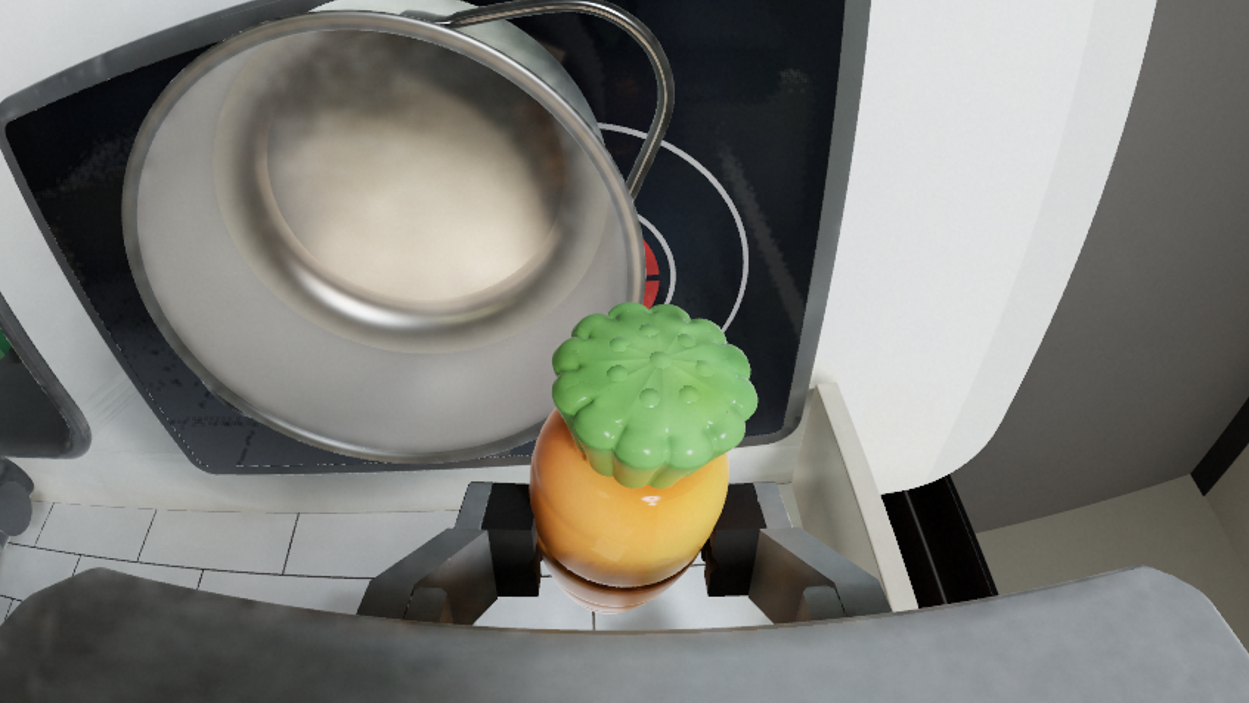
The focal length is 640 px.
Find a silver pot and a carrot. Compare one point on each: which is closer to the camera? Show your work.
Silver pot: at (437, 192), depth ≈ 17.2 cm
Carrot: at (651, 437), depth ≈ 8.6 cm
Depths: 8.6 < 17.2
Closer to the camera: carrot
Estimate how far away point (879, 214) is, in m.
0.19
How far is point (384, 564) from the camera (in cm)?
26.5
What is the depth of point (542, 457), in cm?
10.7
